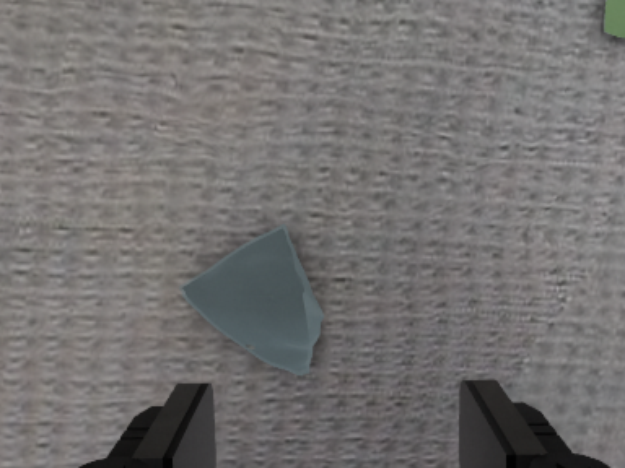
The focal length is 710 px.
What's the camera depth reading for the grey triangle at x=264, y=319?
1. 46.9 centimetres
2. 90.1 centimetres
3. 12.7 centimetres
4. 24.4 centimetres
4.
What's the camera depth reading for point x=459, y=342?
1. 14.4 centimetres
2. 28.2 centimetres
2.
What's the camera depth reading for point x=210, y=449?
1. 14.7 centimetres
2. 9.7 centimetres
1.
What's the camera depth reading for point x=448, y=134?
1. 9.6 centimetres
2. 27.2 centimetres
3. 13.6 centimetres
4. 19.2 centimetres
2.
What's the camera depth reading for point x=565, y=47?
1. 6.2 centimetres
2. 57.7 centimetres
3. 27.5 centimetres
4. 13.1 centimetres
3.
What's the camera depth reading for point x=153, y=392?
1. 14.5 centimetres
2. 26.6 centimetres
3. 48.8 centimetres
2.
how far the grey triangle at x=264, y=319 from point x=448, y=134
1. 10.0 centimetres
2. 3.5 centimetres
3. 17.0 centimetres
4. 5.9 centimetres
1.
At what distance from the camera does point x=189, y=221 appear?
1. 51.2 centimetres
2. 26.1 centimetres
2.
